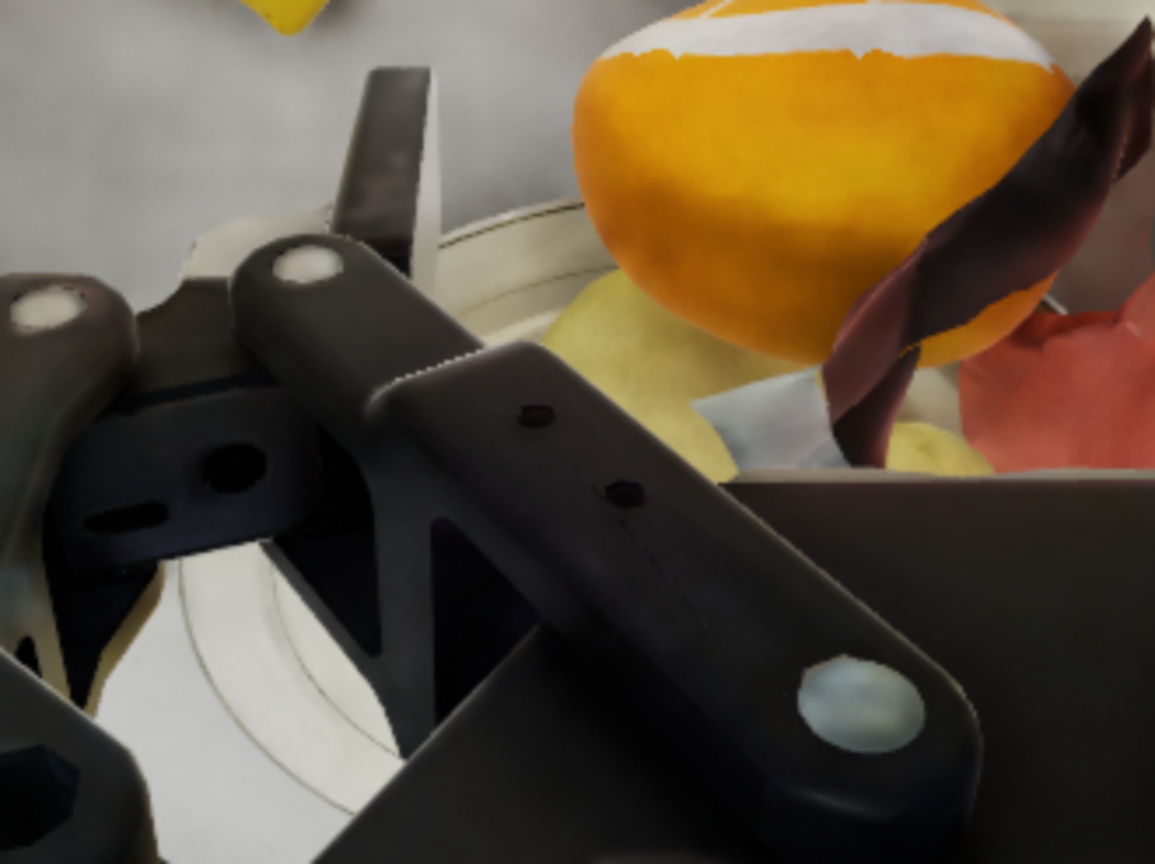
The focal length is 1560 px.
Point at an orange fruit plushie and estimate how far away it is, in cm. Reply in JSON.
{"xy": [796, 96], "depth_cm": 14.9}
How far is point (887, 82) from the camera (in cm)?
14.7
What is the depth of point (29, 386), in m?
0.104
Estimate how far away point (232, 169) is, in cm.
22.4
